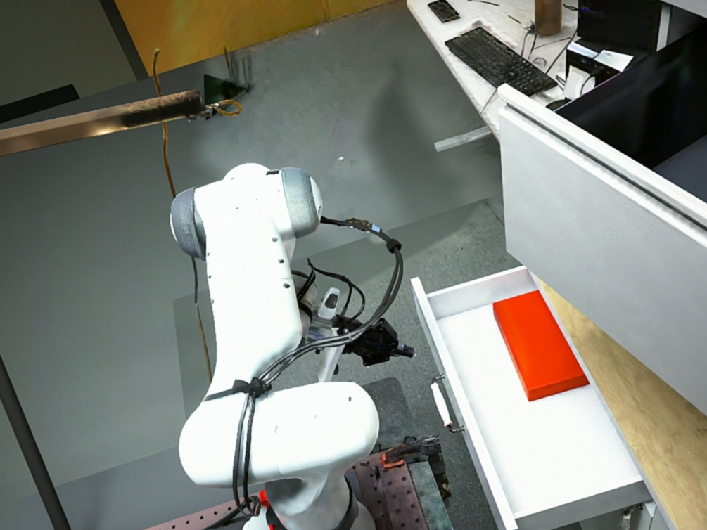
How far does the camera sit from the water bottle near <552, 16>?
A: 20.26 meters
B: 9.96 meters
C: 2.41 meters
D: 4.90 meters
C
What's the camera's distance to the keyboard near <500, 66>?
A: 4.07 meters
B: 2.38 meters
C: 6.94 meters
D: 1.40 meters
B
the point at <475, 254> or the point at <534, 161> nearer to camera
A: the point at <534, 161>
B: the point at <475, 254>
A
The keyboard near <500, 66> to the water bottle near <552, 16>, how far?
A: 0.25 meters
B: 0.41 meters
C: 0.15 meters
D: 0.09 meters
A
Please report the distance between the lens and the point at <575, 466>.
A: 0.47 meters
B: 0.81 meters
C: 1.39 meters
C
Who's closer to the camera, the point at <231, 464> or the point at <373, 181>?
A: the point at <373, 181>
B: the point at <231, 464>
B
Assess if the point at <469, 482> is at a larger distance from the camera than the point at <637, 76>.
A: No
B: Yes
B
